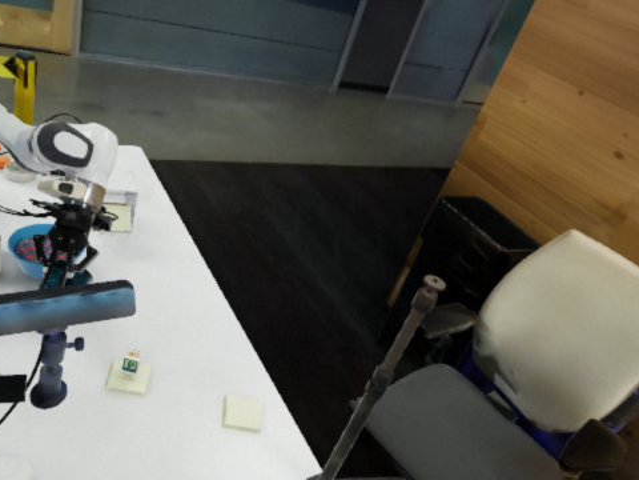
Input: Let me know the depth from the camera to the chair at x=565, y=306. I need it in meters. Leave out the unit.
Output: 1.72
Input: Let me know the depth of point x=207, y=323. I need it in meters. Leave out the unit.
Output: 1.33
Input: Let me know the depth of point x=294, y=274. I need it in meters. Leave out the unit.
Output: 3.02
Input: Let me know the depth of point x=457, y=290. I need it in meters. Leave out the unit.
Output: 2.18
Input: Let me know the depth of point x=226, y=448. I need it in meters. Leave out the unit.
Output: 1.05
